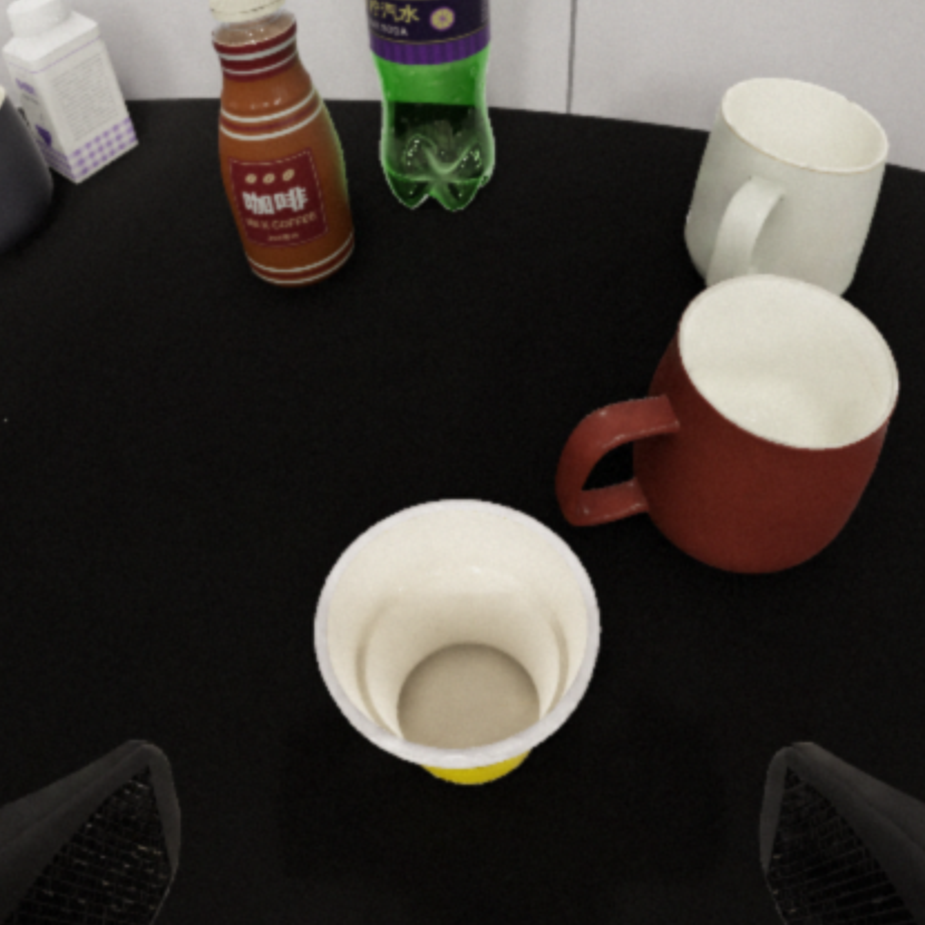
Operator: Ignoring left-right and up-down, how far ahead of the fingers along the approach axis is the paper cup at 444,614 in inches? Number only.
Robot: 5.9
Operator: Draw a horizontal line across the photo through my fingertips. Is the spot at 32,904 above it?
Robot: no
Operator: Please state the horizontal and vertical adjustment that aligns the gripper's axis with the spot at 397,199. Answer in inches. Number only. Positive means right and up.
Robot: [-2.1, +5.5]
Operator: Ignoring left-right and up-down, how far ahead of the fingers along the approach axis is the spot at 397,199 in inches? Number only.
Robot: 14.2
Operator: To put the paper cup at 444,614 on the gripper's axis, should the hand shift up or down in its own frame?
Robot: down
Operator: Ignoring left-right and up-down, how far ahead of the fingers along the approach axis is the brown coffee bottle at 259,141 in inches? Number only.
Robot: 9.5
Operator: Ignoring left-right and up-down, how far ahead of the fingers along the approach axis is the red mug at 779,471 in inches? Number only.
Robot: 5.4
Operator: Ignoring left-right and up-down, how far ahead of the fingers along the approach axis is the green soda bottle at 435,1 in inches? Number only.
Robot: 9.9
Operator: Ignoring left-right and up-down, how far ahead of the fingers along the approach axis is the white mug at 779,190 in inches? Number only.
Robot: 9.5
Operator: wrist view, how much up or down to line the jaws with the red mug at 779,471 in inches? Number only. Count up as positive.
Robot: +1.0
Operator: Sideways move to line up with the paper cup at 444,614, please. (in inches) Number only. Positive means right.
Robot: -0.6
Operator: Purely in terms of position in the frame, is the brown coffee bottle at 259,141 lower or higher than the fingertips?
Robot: higher
